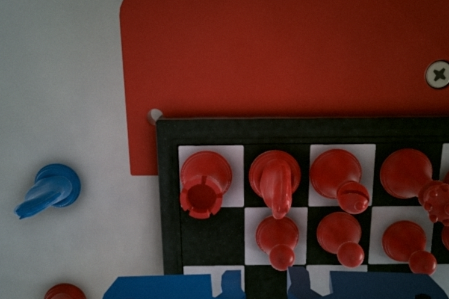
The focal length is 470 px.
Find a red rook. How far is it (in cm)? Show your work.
Location: (199, 168)
Edges: (181, 184), (230, 184)
Span in pixels = 230 − 181 = 49 px
Actual span ≈ 1.6 cm
Distance = focal length × actual span ÷ span in pixels = 470 × 1.6 ÷ 49 = 15.3 cm
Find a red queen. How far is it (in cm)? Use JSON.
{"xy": [411, 166], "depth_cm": 14.6}
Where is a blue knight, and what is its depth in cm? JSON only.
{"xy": [58, 182], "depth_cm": 16.4}
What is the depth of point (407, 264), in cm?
16.5
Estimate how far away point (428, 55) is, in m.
0.15
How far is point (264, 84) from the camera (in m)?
0.16
